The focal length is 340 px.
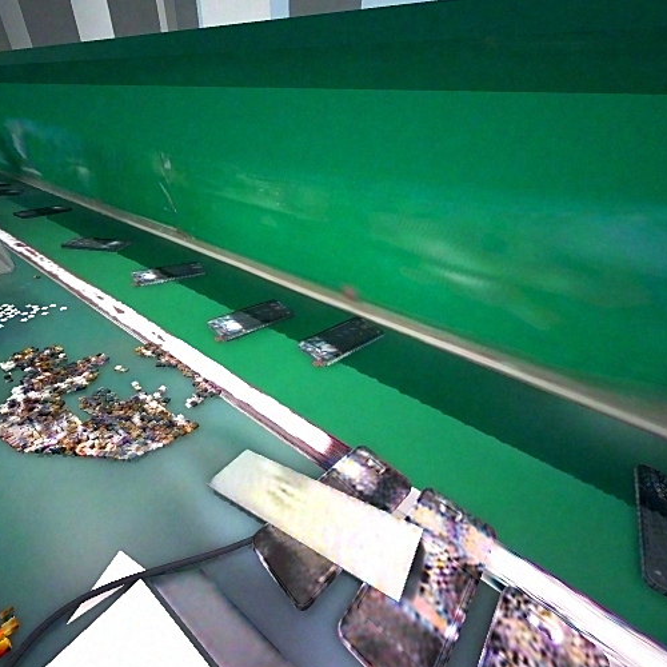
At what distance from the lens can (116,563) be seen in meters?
0.323

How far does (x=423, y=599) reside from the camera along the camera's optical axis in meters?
0.307

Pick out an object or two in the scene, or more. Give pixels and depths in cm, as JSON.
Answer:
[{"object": "pale card", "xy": [320, 511], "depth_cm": 36.3}, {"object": "mottled phone", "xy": [443, 588], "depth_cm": 31.4}]

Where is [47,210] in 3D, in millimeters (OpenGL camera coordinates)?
(-1158, 498, -1377)

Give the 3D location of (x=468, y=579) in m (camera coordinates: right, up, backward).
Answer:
(0.126, -0.230, -0.321)

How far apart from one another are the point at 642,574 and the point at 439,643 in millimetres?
253

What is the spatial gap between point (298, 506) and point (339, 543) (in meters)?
0.057

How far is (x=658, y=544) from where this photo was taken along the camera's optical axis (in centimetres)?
38.6

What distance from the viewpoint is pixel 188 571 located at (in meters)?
0.319

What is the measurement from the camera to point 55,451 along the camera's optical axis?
414 mm

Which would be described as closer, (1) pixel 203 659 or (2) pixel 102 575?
(1) pixel 203 659

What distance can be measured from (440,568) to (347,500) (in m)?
0.107

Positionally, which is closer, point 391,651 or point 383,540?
point 391,651

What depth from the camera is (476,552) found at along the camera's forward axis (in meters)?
0.339

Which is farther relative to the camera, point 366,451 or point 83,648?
point 366,451

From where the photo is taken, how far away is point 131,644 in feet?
0.887

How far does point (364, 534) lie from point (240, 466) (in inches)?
6.25

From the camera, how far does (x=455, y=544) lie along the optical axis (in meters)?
0.344
